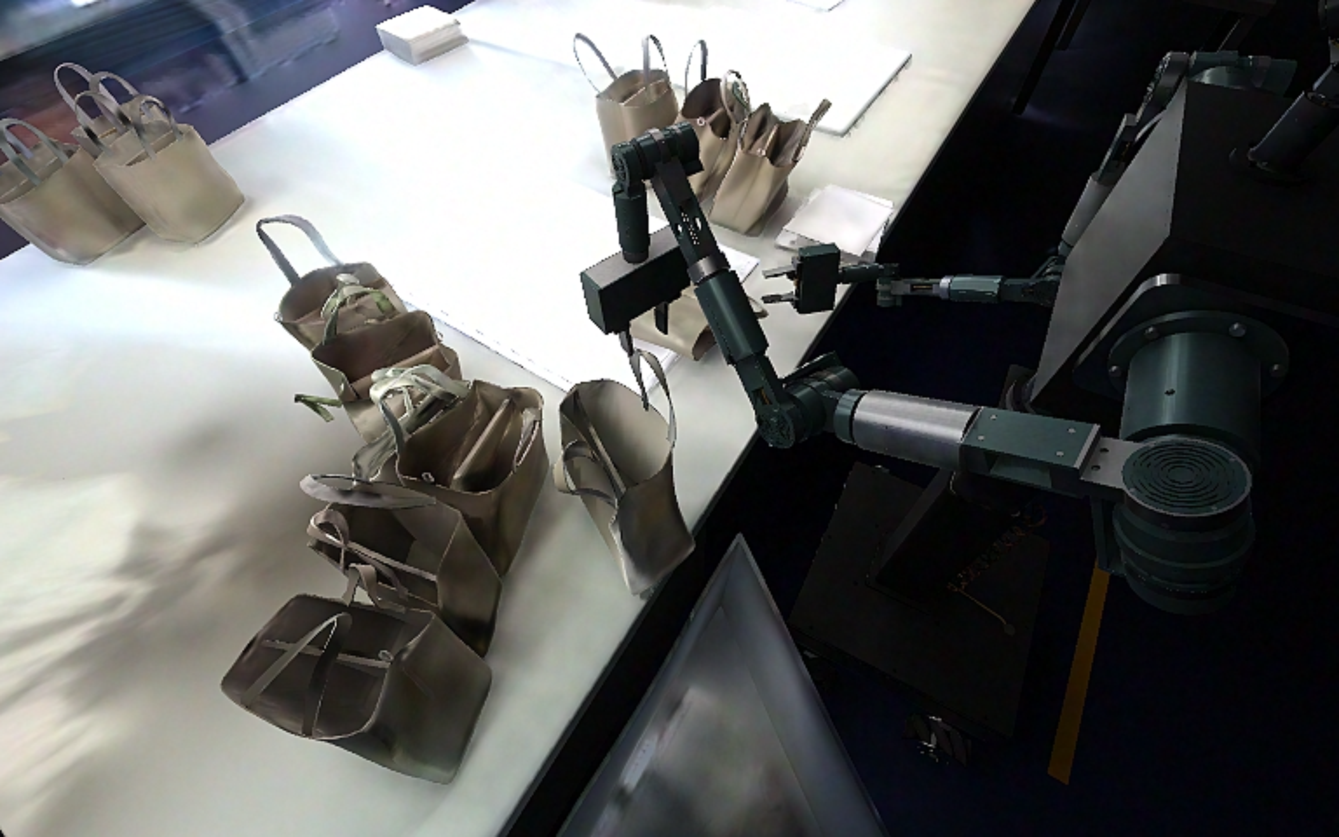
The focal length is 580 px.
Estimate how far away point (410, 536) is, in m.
1.132
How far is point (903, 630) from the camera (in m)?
1.478
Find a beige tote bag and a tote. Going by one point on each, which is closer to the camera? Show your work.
Beige tote bag: pixel (642, 529), depth ~ 97.0 cm
Tote: pixel (384, 705), depth ~ 75.1 cm
Depths: 75.1 < 97.0
Closer: tote
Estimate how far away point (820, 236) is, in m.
1.524
